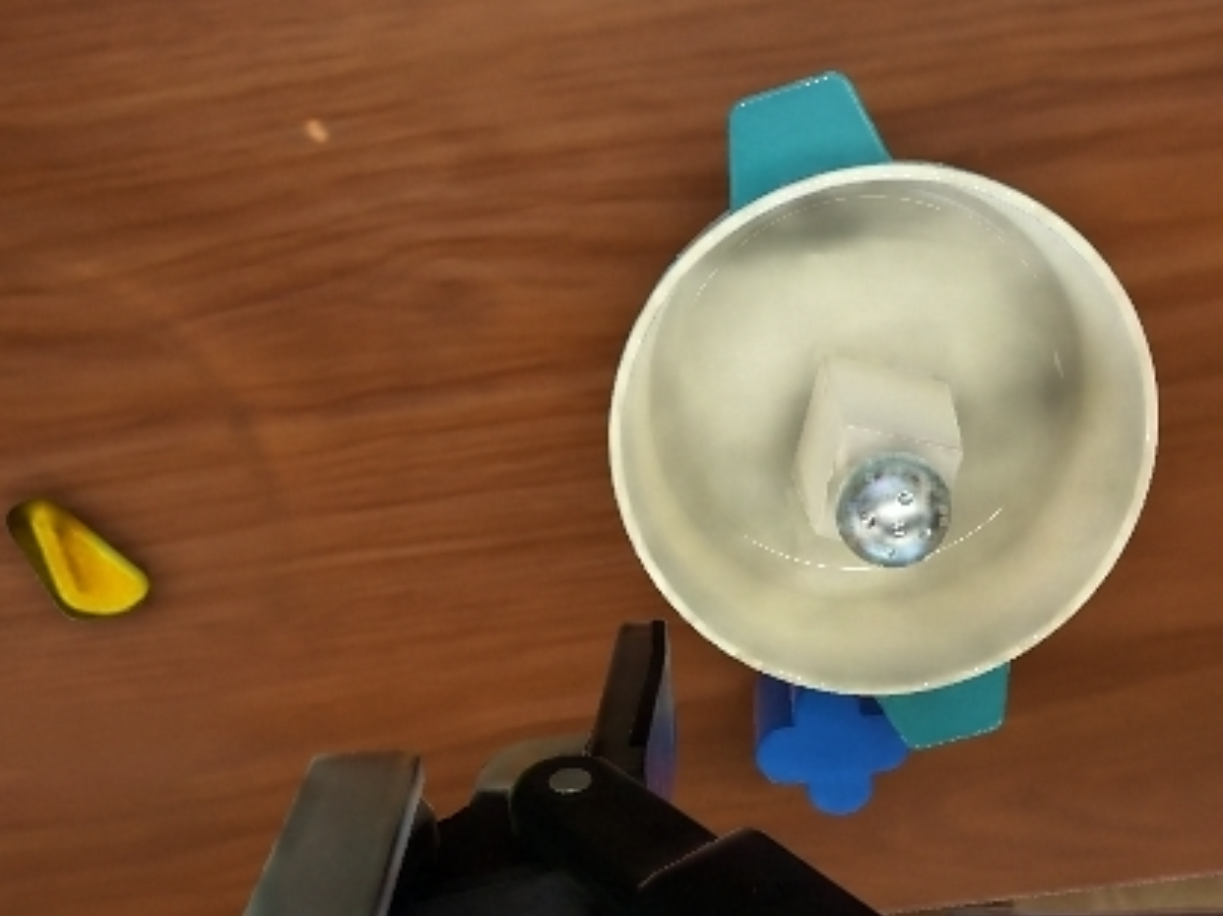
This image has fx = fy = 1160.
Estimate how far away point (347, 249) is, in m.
0.30
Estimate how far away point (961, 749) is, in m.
0.37
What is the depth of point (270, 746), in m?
0.37
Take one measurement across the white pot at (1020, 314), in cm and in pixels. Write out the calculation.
Physical size ≈ 12.5 cm
Edges: (720, 648), (1018, 189)
Size in the image = √((1018 − 720)² + (648 − 189)²) = 547 px
